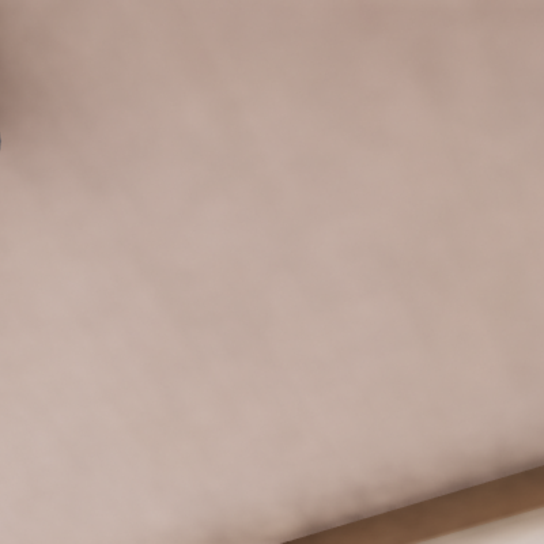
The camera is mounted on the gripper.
fingertip-to-point at (442,212) lateral offset = right by 0.036 meters
the point at (211,282) horizontal side vs hand = left
EE vertical move in image to aim at the point at (211,282) = down
forward end effector travel left to the point at (442,212) = 0.072 meters
